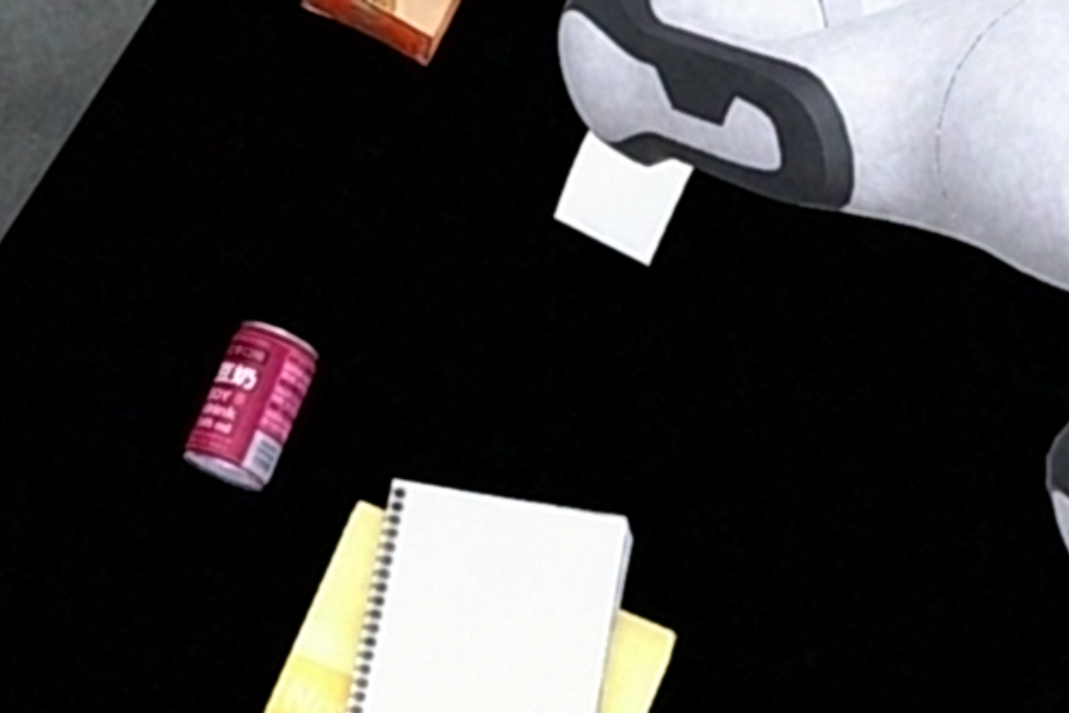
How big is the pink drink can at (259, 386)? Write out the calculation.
Real span: about 9.8 cm
Edge pixels: (220, 479), (283, 330)
Apparent span = sqrt((283 - 220)^2 + (479 - 330)^2) = 162 px
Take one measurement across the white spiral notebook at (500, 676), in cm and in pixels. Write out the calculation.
Real span: about 14.7 cm
Edge pixels: (357, 652), (603, 694)
Apparent span = sqrt((603 - 357)^2 + (694 - 652)^2) = 250 px
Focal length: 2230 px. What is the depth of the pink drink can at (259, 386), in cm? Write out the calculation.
Depth = focal length * real span / apparent span = 2230 * 9.8 / 162 = 134.9 cm
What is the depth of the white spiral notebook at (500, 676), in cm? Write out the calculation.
Depth = focal length * real span / apparent span = 2230 * 14.7 / 250 = 131.1 cm
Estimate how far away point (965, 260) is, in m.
1.42
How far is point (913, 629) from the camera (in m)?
1.38
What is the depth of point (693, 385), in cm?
138.2
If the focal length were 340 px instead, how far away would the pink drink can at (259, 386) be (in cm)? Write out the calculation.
Depth = focal length * real span / apparent span = 340 * 9.8 / 162 = 20.6 cm
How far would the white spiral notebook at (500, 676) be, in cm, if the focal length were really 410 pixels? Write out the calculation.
Depth = focal length * real span / apparent span = 410 * 14.7 / 250 = 24.1 cm
